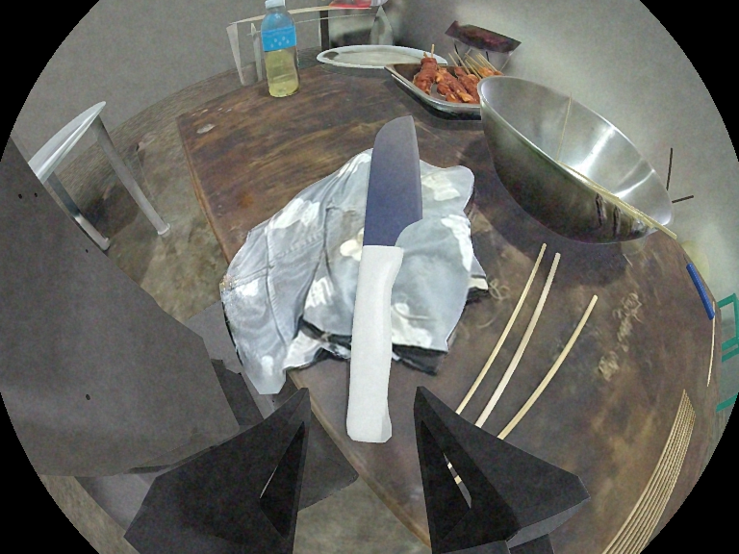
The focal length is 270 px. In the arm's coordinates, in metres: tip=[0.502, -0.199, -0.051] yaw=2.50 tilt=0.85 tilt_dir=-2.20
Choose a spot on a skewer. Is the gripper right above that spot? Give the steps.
Skewer: pixel (522, 413)
Going straight down, the gripper lands at: (362, 403)
Gap right in the picture ≈ 0.109 m
Gap up in the picture ≈ -0.015 m
Picture right, in the arm's axes = (cos(yaw), sin(yaw)) = (cos(2.50), sin(2.50)) = (-0.801, 0.598)
Picture up, in the arm's axes = (-sin(yaw), cos(yaw)) = (-0.598, -0.801)
Move = gap right · picture right + gap up · picture up = 0.109 · (-0.801, 0.598) + (-0.015) · (-0.598, -0.801) = (-0.078, 0.077) m
New position = tip + move = (0.502, -0.199) + (-0.078, 0.077) = (0.424, -0.122) m
Length of the move = √((-0.078)² + 0.077²) = 0.110 m
Lined up (within 0.02 m)? 0.110 ≥ 0.02, so no
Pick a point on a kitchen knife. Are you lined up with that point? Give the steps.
Kitchen knife: pixel (374, 280)
Going straight down, the gripper lands at: (362, 403)
Gap right in the picture ≈ 0.007 m
Gap up in the picture ≈ 0.070 m
Picture right, in the arm's axes = (cos(yaw), sin(yaw)) = (cos(2.50), sin(2.50)) = (-0.801, 0.598)
Picture up, in the arm's axes = (-sin(yaw), cos(yaw)) = (-0.598, -0.801)
Move = gap right · picture right + gap up · picture up = 0.007 · (-0.801, 0.598) + 0.070 · (-0.598, -0.801) = (-0.047, -0.052) m
New position = tip + move = (0.502, -0.199) + (-0.047, -0.052) = (0.455, -0.251) m
Length of the move = √((-0.047)² + (-0.052)²) = 0.070 m
Lined up (within 0.02 m)? 0.070 ≥ 0.02, so no
